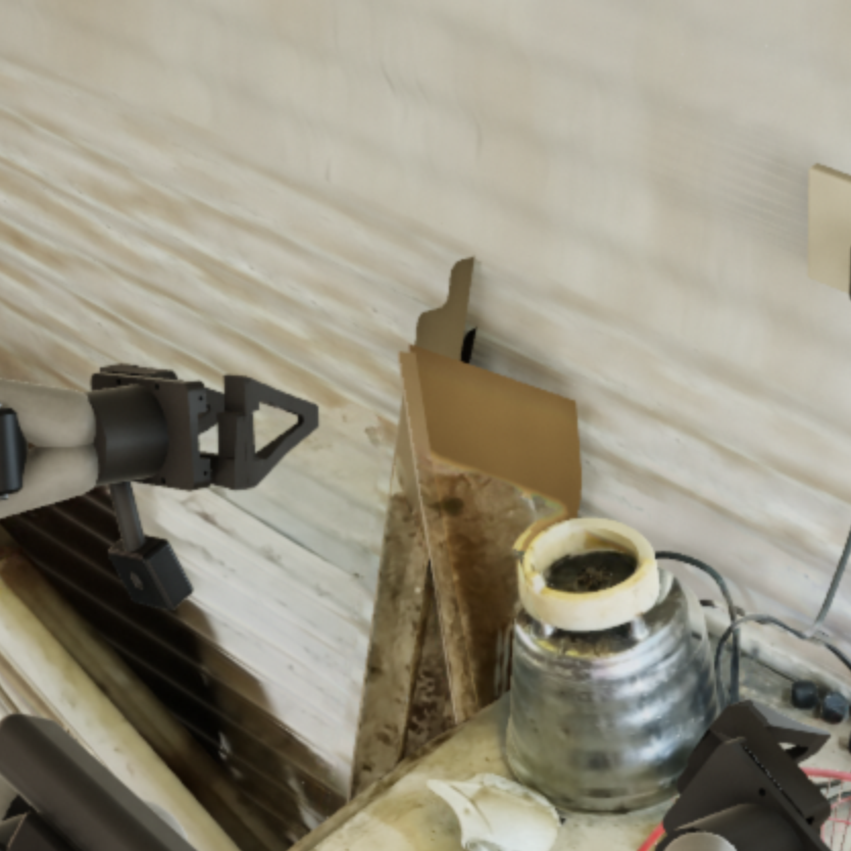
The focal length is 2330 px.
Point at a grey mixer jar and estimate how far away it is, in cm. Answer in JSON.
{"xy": [649, 678], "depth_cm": 176.0}
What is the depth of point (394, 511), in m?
2.143
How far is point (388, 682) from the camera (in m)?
2.234
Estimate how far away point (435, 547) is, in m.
1.998
